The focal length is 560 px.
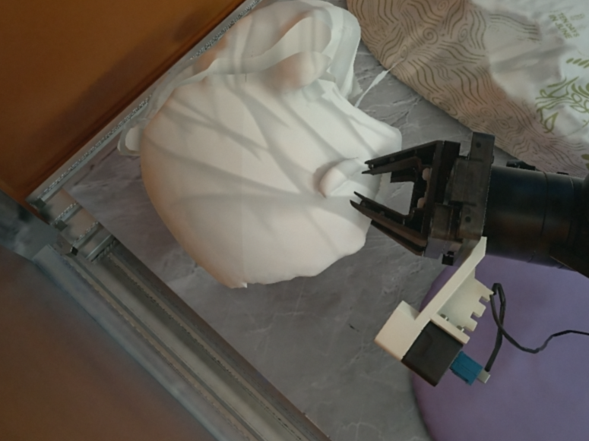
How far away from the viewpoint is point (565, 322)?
0.439 m

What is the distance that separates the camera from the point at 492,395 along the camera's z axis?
1.410 ft

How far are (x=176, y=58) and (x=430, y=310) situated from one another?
41.0cm

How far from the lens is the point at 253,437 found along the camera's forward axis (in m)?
0.508

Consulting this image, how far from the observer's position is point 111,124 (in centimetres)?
56.7

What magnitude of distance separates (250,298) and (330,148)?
0.184 m

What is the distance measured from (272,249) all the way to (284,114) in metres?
0.089

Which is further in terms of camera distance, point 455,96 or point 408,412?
point 455,96

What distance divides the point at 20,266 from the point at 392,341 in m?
0.335

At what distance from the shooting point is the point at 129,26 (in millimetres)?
512

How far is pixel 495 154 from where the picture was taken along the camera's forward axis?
52.4 cm

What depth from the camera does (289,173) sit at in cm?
36.0

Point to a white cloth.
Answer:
(249, 124)

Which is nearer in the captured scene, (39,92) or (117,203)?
(39,92)

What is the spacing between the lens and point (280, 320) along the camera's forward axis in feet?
1.590

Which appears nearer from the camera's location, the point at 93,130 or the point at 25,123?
the point at 25,123

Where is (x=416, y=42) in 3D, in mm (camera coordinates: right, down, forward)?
(115, -167, 511)

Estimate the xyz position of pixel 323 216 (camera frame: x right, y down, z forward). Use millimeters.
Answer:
(19, -3, 359)
